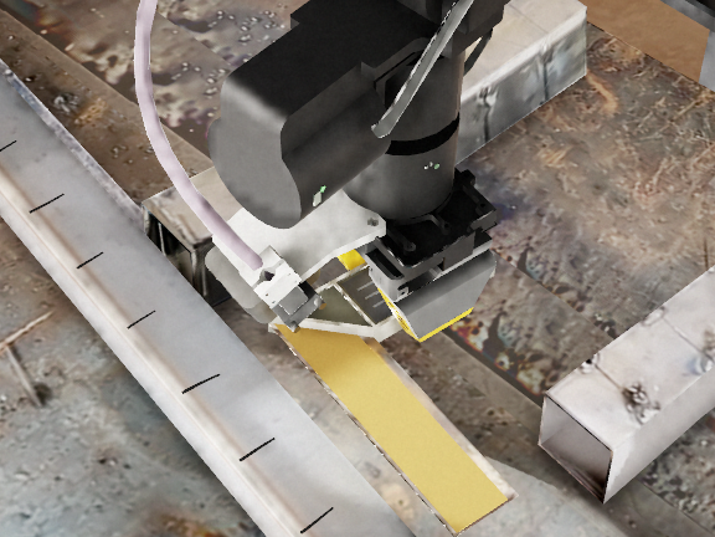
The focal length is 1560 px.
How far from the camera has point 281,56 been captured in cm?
65.5

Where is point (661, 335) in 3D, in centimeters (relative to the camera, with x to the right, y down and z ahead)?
(16.1, 3.5, 83.3)

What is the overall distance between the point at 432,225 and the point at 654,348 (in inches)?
5.90

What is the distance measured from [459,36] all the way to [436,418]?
0.733 feet

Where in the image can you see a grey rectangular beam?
[287, 496]

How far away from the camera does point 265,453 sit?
0.796 metres

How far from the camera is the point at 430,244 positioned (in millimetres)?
757

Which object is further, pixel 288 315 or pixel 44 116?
pixel 44 116

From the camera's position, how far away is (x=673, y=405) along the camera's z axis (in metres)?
0.812

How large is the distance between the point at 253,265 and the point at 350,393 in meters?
0.116

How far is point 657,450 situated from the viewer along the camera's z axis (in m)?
0.841

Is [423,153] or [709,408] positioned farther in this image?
[709,408]

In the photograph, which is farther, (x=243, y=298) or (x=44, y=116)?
(x=44, y=116)

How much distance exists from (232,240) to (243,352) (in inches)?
5.28

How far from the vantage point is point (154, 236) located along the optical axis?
35.50 inches

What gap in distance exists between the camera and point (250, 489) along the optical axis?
79.3cm

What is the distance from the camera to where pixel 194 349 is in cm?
83.5

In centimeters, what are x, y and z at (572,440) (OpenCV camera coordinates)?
(11.7, 9.4, 85.2)
